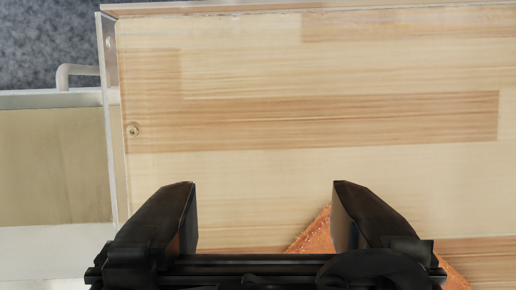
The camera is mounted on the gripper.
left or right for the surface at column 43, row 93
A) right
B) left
B) left
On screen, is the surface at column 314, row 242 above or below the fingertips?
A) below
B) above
A) below
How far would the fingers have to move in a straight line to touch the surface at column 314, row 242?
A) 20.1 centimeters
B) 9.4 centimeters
B) 9.4 centimeters
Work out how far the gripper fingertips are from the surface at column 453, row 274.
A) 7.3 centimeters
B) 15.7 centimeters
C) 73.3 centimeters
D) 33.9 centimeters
B) 15.7 centimeters
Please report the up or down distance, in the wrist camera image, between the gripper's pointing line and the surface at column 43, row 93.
Up by 0.6 centimeters
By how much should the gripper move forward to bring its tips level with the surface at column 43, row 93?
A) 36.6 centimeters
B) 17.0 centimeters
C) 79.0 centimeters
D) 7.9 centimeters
B) 17.0 centimeters
